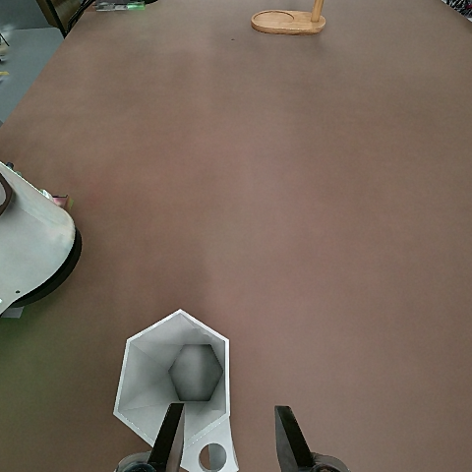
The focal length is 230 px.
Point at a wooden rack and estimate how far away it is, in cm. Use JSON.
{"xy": [299, 22], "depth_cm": 66.4}
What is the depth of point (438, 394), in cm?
23.2
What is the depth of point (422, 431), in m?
0.219
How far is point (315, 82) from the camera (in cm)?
52.8
